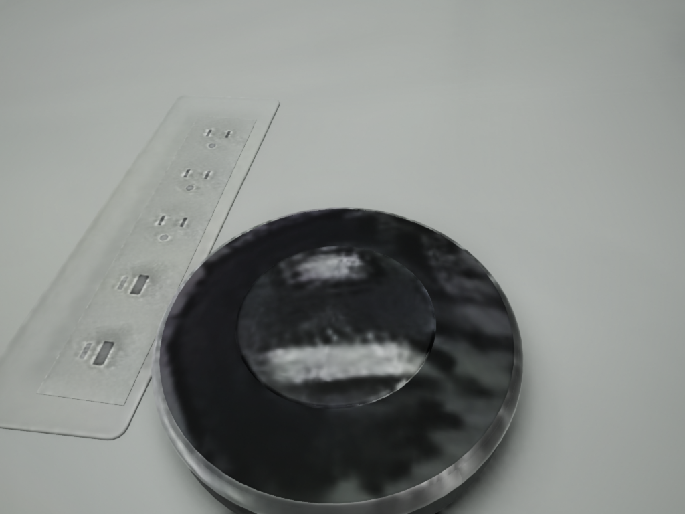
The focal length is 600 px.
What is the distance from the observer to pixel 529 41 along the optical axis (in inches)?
16.68

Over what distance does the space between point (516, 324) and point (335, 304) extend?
68mm

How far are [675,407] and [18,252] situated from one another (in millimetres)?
303

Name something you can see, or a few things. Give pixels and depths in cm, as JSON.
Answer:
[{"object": "black round conference puck", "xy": [325, 364], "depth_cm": 20.5}]

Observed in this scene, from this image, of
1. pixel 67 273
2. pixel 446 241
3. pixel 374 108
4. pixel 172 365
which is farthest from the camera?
pixel 374 108

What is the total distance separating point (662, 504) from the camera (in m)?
0.20

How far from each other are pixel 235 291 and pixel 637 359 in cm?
16.3

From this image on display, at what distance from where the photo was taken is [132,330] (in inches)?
10.30

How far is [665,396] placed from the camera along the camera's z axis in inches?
9.10

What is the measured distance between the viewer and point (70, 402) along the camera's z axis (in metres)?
0.24

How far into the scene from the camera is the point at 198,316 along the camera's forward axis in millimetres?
227

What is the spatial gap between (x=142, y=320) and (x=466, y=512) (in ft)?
0.51

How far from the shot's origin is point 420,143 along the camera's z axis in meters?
0.35

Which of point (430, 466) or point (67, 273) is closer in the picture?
point (430, 466)

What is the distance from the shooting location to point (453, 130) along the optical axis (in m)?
0.35

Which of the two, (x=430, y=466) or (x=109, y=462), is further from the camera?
(x=109, y=462)

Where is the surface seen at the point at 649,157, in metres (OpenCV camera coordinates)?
(0.168, -0.055, 0.330)

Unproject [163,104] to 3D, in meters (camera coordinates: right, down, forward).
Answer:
(-0.115, -0.098, 0.388)
